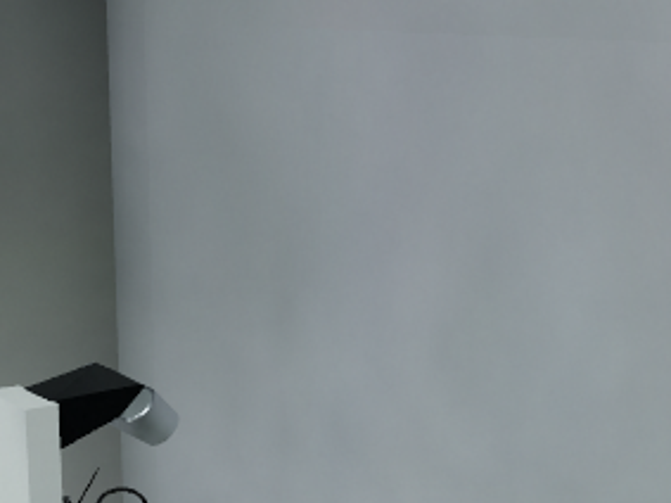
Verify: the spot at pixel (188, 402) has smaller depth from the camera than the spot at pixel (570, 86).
no
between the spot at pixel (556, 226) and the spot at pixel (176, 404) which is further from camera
spot at pixel (176, 404)
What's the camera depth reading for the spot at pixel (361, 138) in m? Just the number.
1.83
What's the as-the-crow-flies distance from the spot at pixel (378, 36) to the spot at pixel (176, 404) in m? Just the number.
0.66
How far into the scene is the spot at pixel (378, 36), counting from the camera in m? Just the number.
1.79
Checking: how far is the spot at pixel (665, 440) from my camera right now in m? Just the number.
1.51
